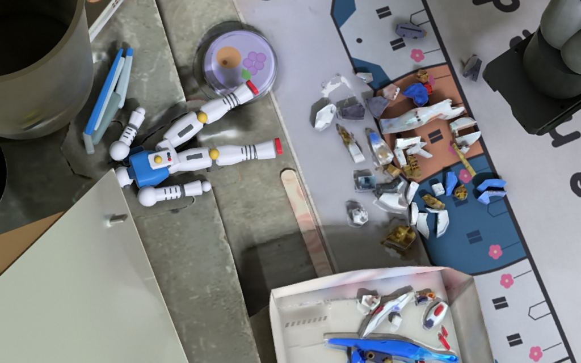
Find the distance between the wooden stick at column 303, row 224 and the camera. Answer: 123.4 centimeters, roughly.
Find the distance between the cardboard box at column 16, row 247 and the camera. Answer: 108.6 centimeters, roughly.
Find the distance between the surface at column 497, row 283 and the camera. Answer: 122.2 centimeters, roughly.
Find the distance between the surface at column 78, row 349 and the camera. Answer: 106.4 centimeters, roughly.
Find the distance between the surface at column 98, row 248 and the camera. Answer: 108.5 centimeters, roughly.
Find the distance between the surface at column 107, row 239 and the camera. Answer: 108.7 centimeters, roughly.
